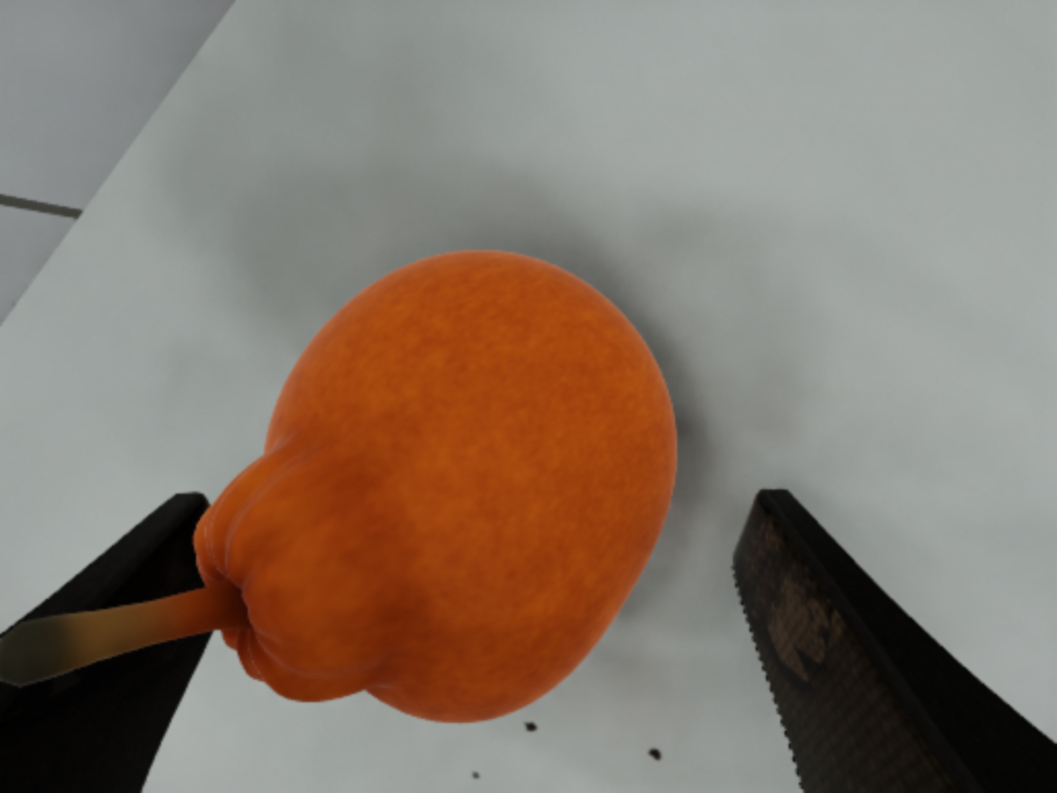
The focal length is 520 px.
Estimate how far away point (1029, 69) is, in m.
0.091
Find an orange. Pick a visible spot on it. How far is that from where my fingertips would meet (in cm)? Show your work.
Where the fingertips would meet: pixel (482, 521), depth ≈ 10.1 cm
Orange: pixel (432, 438), depth ≈ 7.2 cm
Forward = object depth − fingertip depth = 7.2 − 10.1 = -2.9 cm
Right of the fingertips ≈ -0.5 cm
Down from the fingertips ≈ -1.8 cm
Straight-line distance = √(forward² + right² + down²) = √((-2.9)² + (-0.5)² + (-1.8)²) = 3.4 cm
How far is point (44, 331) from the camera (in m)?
0.204
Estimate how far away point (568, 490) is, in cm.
7.7
